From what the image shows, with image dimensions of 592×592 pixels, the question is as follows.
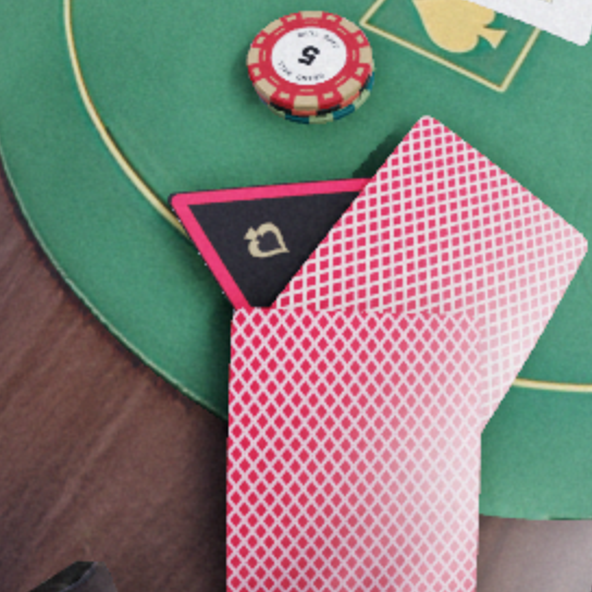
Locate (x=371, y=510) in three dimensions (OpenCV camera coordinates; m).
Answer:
(0.018, 0.053, 0.140)

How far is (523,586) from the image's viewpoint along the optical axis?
0.14 m

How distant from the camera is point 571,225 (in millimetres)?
162

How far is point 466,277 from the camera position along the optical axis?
0.15 m

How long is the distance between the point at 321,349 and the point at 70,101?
0.13m

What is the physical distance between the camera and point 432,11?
7.39 inches

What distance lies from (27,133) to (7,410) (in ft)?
0.31

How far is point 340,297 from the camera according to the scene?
0.15m

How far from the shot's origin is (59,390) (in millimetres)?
165

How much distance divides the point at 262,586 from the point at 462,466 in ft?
0.19

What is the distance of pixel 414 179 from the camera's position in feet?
0.52

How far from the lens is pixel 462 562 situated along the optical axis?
0.14m

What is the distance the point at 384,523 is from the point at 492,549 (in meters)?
0.03

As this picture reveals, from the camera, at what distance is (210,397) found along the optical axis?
0.518 feet

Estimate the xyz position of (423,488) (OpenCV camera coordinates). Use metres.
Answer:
(0.031, 0.049, 0.141)

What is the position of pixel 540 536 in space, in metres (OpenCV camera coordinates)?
(0.064, 0.066, 0.141)
